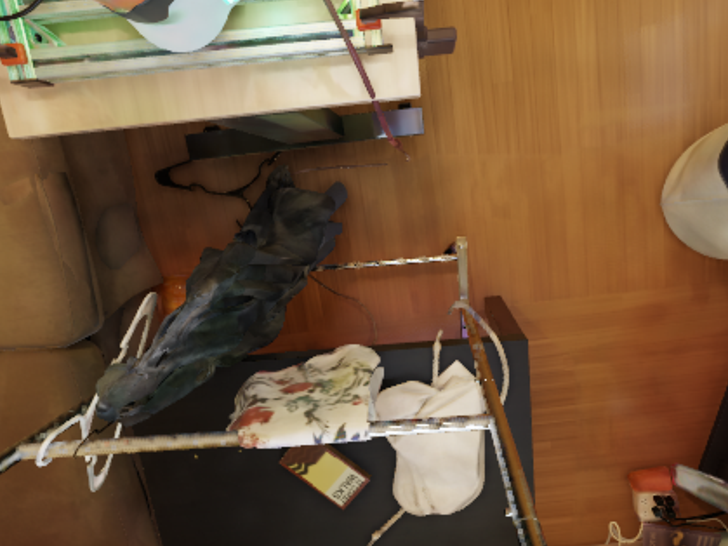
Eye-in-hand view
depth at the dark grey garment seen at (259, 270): 3.4 feet
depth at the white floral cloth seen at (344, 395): 2.7 feet
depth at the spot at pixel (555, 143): 4.7 feet
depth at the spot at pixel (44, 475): 4.2 feet
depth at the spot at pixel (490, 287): 5.0 feet
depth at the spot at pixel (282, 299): 4.0 feet
